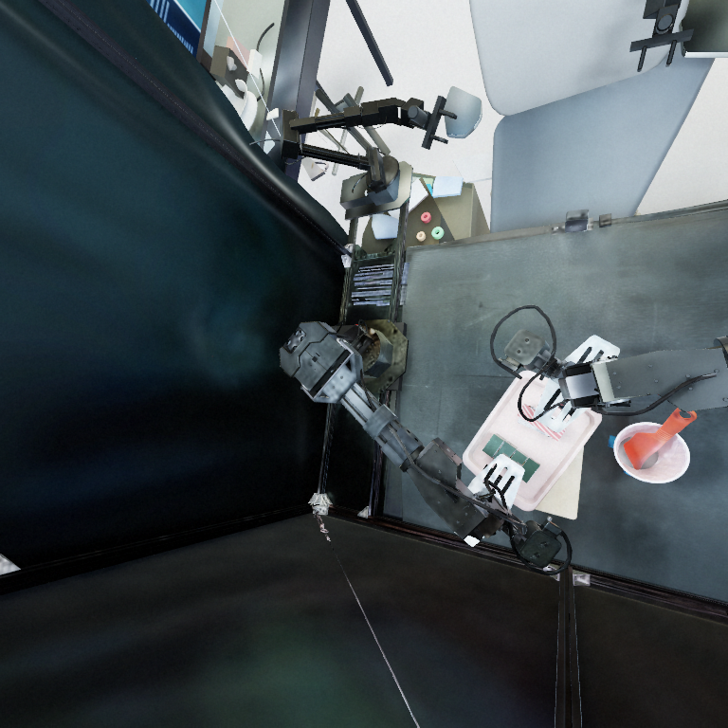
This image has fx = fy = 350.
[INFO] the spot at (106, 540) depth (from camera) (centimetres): 54
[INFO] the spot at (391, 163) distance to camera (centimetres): 99
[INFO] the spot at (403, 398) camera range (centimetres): 94
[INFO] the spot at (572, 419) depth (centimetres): 51
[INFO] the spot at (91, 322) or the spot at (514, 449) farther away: spot at (514, 449)
